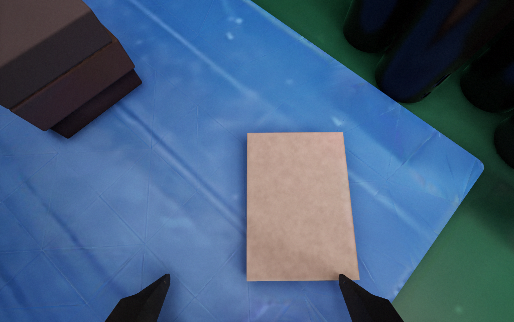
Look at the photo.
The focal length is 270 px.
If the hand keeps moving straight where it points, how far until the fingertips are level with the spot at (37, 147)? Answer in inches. 2.1 inches along the approach axis.
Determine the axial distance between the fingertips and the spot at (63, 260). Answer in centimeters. Estimated 1.8 centimeters.
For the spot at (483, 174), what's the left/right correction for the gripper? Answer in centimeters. Roughly 17.4 centimeters right.
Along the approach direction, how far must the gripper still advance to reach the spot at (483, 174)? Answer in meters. 0.047 meters more.
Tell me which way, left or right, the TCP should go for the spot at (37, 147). Easy: left.
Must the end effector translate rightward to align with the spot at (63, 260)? No
